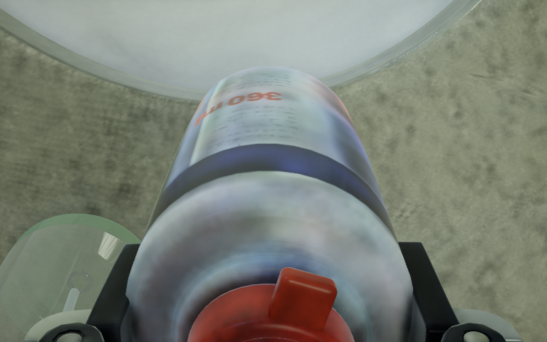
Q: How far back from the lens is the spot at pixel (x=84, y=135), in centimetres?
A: It's roughly 29.4 cm from the lens.
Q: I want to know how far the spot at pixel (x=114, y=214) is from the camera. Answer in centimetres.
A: That's 31.0 cm.
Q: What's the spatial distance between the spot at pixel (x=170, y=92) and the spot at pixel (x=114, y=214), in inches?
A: Around 2.7 in, point to point.
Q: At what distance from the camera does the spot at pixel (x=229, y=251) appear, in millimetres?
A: Its depth is about 120 mm.
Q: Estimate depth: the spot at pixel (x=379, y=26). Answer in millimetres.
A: Maybe 323 mm.
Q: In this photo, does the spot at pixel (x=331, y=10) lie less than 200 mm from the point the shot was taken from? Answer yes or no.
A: No
